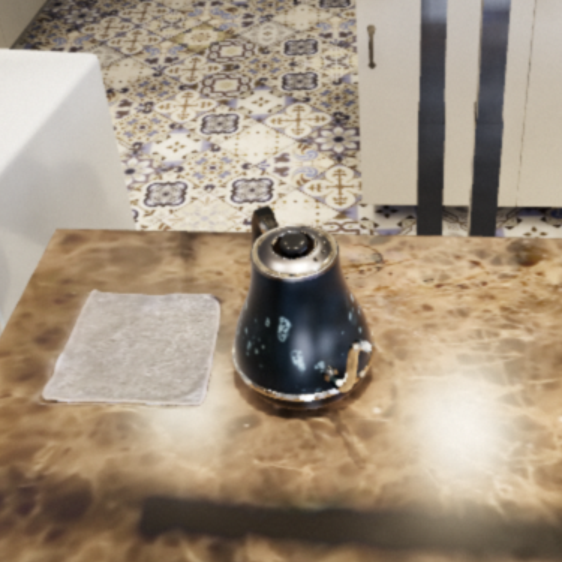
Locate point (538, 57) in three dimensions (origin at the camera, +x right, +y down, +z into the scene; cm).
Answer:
(66.9, -57.9, 240.5)

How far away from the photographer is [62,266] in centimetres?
125.1

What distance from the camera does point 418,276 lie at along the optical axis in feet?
3.863

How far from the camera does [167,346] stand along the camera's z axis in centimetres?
111.3

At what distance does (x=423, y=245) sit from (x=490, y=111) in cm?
40.1

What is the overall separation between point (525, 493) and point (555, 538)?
0.054 m

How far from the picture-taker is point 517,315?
43.72 inches

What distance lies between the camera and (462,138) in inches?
102.12

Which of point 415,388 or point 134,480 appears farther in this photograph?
point 415,388

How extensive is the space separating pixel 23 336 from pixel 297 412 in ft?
1.200

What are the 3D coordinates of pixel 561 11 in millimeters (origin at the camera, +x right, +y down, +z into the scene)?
(701, -675, 2315)

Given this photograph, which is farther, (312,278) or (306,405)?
(306,405)

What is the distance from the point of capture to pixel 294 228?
98.6cm

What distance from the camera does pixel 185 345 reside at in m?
1.112

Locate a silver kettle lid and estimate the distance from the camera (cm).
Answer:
(298, 254), 96.2 cm

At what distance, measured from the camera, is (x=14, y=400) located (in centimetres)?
107.1

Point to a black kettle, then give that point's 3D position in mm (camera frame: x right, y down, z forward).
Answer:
(313, 325), at (34, 46, 964)

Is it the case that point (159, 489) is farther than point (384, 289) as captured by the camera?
No

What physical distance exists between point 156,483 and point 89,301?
0.305 meters
